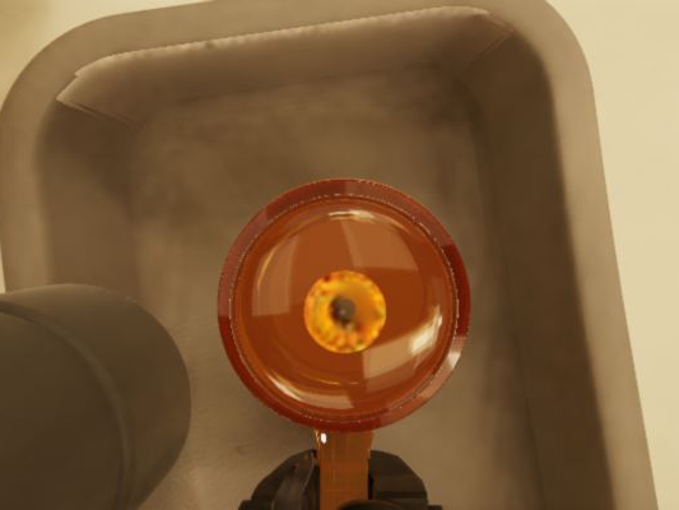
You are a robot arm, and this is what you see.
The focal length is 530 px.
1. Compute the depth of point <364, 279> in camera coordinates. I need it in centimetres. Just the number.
15
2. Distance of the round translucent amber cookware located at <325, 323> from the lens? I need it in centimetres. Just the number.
16
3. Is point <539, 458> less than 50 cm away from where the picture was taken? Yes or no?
yes
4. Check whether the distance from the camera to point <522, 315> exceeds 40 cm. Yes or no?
no
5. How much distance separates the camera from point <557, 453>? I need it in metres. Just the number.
0.19
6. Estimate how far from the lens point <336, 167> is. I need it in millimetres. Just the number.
222
